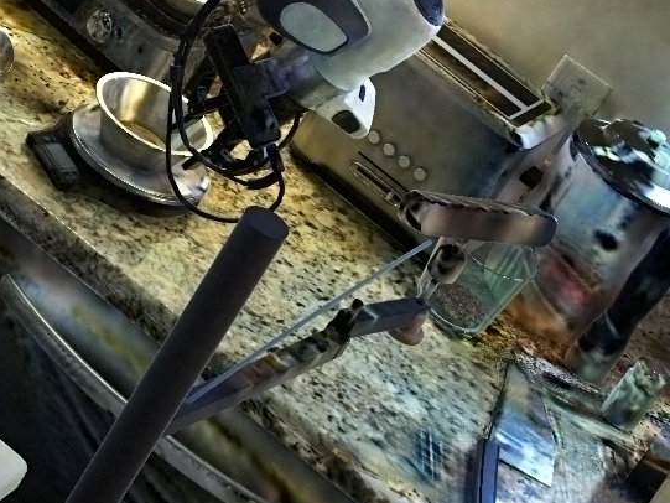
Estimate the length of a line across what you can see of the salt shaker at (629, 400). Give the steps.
Real size ≈ 8.6 cm
Endpoints: (612, 423), (659, 363)
Size in pixels = √((659 - 612)² + (423 - 363)²) = 76 px
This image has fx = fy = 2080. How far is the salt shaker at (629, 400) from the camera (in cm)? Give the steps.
Depth = focal length · real size / size in pixels = 2080 · 8.6 / 76 = 235.4 cm
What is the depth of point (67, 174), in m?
2.182
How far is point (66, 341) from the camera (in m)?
2.182
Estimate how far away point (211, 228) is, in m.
2.267
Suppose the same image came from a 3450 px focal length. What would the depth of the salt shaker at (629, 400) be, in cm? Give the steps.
Depth = focal length · real size / size in pixels = 3450 · 8.6 / 76 = 390.4 cm
